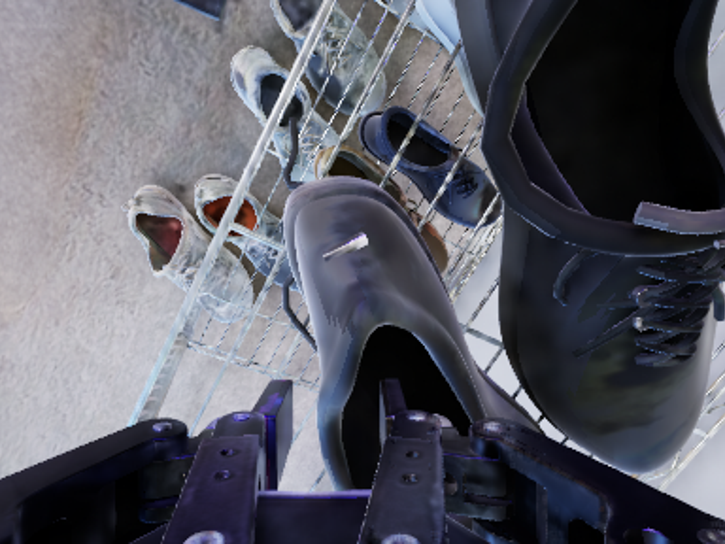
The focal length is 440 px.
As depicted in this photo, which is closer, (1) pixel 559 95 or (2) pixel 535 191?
(2) pixel 535 191

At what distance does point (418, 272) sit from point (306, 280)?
4.5cm

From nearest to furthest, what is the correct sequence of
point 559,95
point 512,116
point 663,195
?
point 512,116 → point 559,95 → point 663,195

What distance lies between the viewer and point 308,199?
0.199m

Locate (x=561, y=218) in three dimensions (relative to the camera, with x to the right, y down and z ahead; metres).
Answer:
(0.068, -0.018, 0.153)

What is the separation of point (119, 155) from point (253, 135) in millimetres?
223

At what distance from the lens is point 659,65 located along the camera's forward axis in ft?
0.623

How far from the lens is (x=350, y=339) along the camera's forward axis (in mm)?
131

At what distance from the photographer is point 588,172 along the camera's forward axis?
20.6cm

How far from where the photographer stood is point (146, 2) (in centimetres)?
66.1

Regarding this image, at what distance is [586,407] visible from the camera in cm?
22.6

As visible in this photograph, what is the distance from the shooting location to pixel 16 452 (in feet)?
2.932

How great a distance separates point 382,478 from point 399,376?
0.162 metres

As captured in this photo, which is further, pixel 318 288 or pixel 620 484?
pixel 318 288

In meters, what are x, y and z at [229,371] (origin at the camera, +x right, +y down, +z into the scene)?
(-0.274, 0.204, 0.906)

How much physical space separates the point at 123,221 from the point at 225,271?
0.198 m

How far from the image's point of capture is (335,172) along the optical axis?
24.41 inches

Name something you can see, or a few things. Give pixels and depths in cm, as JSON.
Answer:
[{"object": "running shoe", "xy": [159, 225], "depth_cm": 74.9}, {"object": "wire shoe rack", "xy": [185, 333], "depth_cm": 70.7}, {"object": "black shoe", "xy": [644, 127], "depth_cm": 20.1}]
